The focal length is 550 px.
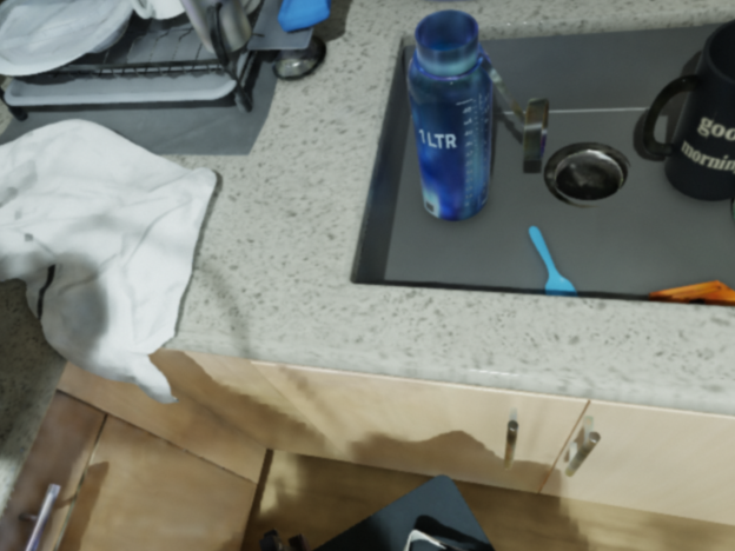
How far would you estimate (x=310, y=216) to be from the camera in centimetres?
65.2

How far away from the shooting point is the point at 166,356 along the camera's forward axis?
0.74 m

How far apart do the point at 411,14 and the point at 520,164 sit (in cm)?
26.0

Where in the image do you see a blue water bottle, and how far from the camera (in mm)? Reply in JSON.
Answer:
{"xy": [462, 68], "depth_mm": 590}

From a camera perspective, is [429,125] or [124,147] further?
[124,147]

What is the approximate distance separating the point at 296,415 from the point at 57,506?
378mm

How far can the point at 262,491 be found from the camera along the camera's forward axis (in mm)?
1354

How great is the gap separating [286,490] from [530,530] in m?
0.58

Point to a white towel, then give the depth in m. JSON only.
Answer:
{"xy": [88, 287], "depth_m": 0.629}

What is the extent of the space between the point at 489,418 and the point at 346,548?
272mm

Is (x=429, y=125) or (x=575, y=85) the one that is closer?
(x=429, y=125)

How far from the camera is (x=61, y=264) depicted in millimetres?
671

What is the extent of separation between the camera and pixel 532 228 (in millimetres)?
766

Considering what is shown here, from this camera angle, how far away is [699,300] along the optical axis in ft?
2.23

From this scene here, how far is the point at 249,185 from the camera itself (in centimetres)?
69.4

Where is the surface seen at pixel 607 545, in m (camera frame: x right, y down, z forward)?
(0.510, 0.581, 1.173)

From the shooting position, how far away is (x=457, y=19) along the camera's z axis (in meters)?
0.60

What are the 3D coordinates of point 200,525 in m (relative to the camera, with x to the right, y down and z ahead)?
(-0.322, 0.482, 1.013)

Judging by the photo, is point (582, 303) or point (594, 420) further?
point (594, 420)
